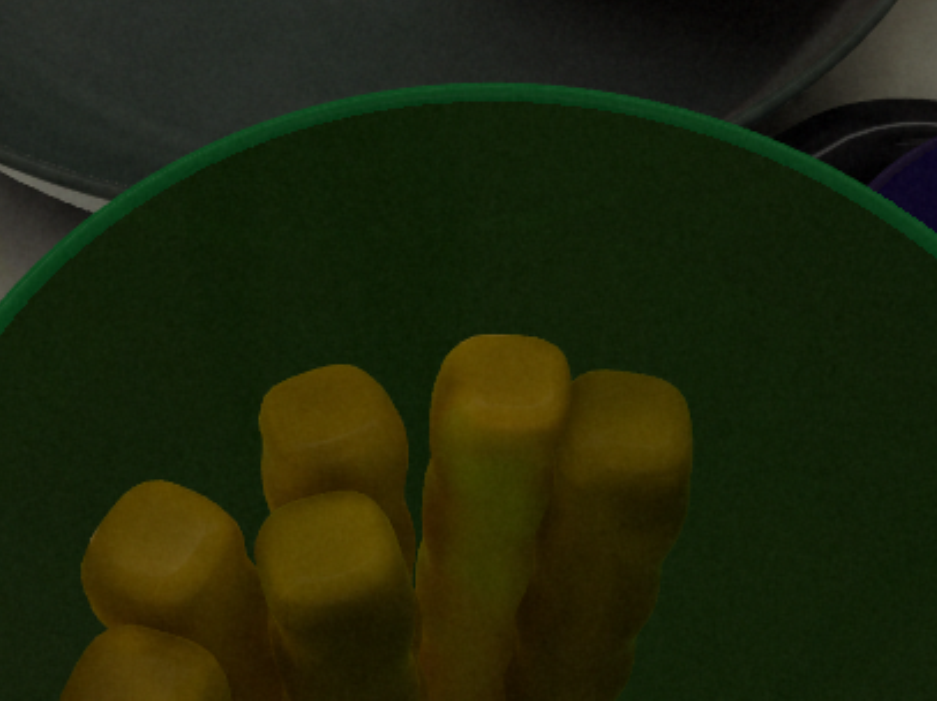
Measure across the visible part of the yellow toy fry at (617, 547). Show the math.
Physical size: about 1.1 cm
Edge pixels: (537, 528), (664, 559)
Size in pixels = sqrt((664 - 537)^2 + (559 - 528)^2) = 131 px
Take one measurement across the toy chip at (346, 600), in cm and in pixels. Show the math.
Physical size: about 1.1 cm
Edge pixels: (270, 615), (412, 588)
Size in pixels = sqrt((412 - 270)^2 + (615 - 588)^2) = 145 px
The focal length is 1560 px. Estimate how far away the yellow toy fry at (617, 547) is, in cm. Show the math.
Depth = focal length * physical size / size in pixels = 1560 * 1.1 / 131 = 13.1 cm
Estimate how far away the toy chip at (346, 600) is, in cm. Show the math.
Depth = focal length * physical size / size in pixels = 1560 * 1.1 / 145 = 11.8 cm
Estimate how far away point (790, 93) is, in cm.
26.3
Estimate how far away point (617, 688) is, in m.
0.14
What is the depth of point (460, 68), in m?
0.31
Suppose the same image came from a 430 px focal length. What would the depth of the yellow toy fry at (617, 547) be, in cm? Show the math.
Depth = focal length * physical size / size in pixels = 430 * 1.1 / 131 = 3.6 cm
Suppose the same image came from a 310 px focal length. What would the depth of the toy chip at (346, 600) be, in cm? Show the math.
Depth = focal length * physical size / size in pixels = 310 * 1.1 / 145 = 2.4 cm
